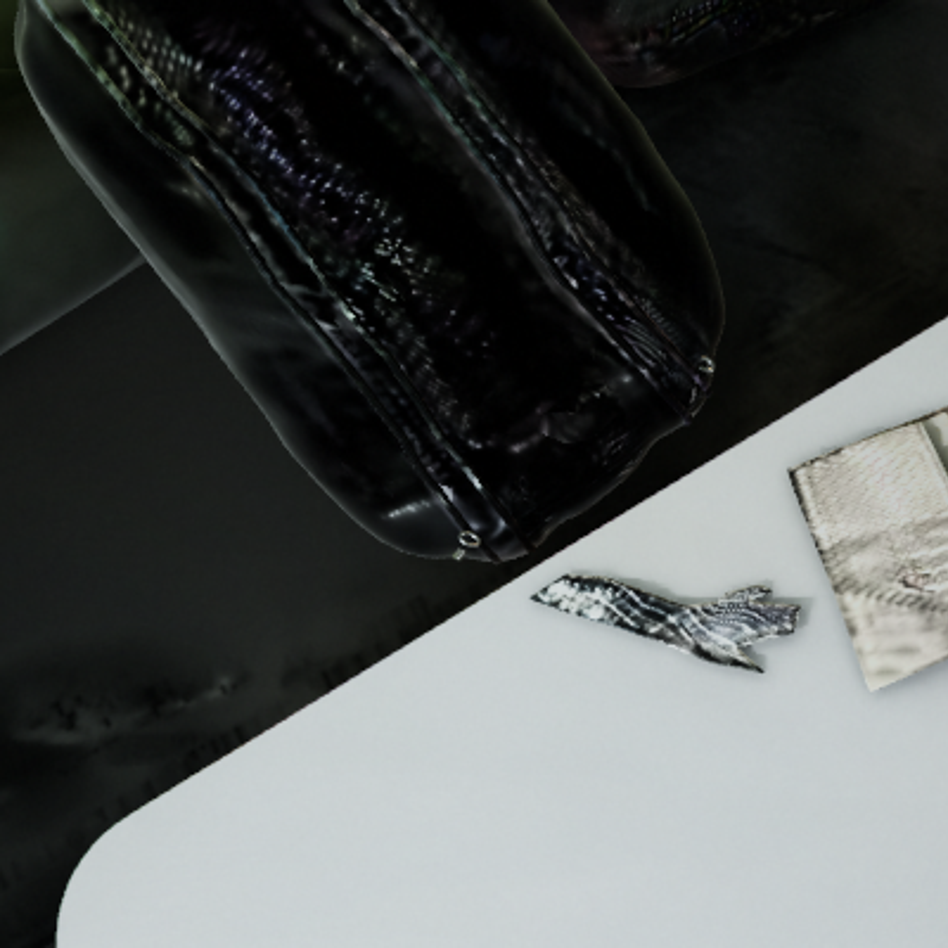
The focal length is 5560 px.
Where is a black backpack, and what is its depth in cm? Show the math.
Pixel: (295, 152)
Endpoints: (203, 331), (580, 46)
Apparent span = sqrt((580 - 203)**2 + (331 - 46)**2) = 473 px
Real span ~ 33.0 cm
Depth = focal length * real span / apparent span = 5560 * 33.0 / 473 = 387.9 cm
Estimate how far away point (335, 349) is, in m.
3.844
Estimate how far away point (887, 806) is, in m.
3.760
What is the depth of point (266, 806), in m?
3.832
